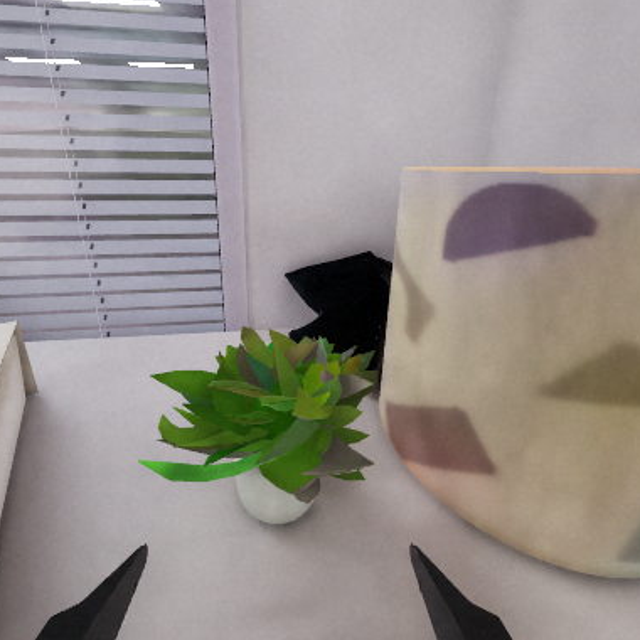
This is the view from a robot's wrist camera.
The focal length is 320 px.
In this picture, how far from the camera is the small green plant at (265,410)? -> About 7in.
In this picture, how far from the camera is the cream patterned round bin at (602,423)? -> About 6in.
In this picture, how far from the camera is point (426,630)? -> About 7in.
